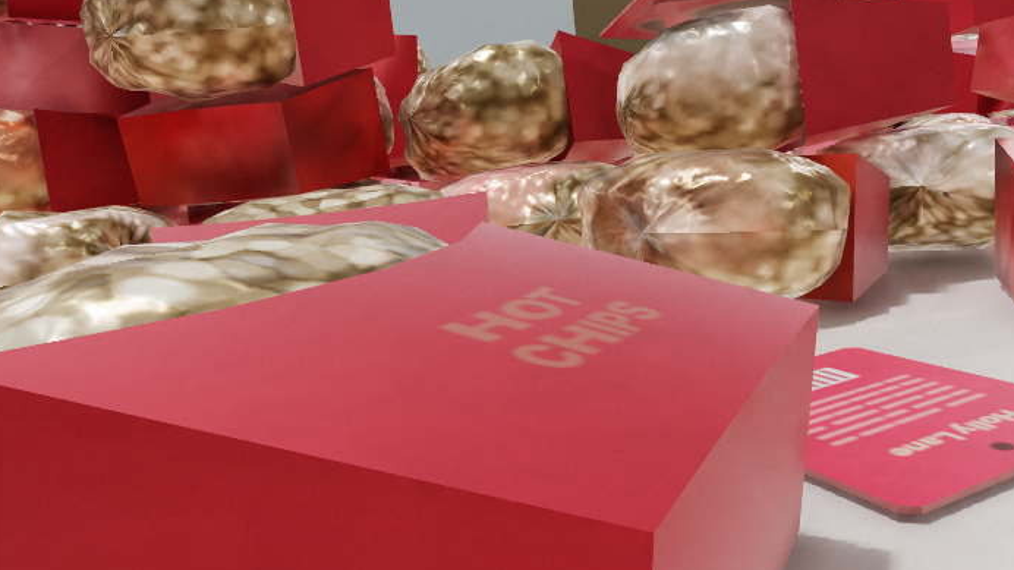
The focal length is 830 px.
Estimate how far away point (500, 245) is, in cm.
10.3
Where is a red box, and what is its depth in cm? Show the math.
Pixel: (717, 60)
Edges: (617, 118), (949, 28)
Size in pixels = sqrt((949 - 617)^2 + (118 - 28)^2) = 344 px
Real size ≈ 9.4 cm
Distance = focal length * real size / size in pixels = 830 * 9.4 / 344 = 22.7 cm
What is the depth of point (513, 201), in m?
0.254
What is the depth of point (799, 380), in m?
0.087
